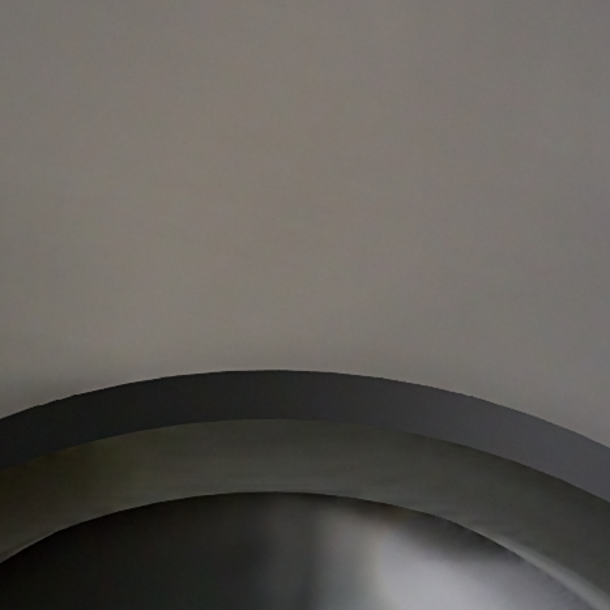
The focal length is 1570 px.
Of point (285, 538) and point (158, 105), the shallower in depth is point (285, 538).
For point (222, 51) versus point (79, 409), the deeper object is point (222, 51).
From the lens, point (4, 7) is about 0.12 metres away.
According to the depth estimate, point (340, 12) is 0.13 metres from the camera.
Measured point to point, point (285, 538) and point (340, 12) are 0.05 metres apart.
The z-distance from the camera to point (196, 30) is 0.13 metres.
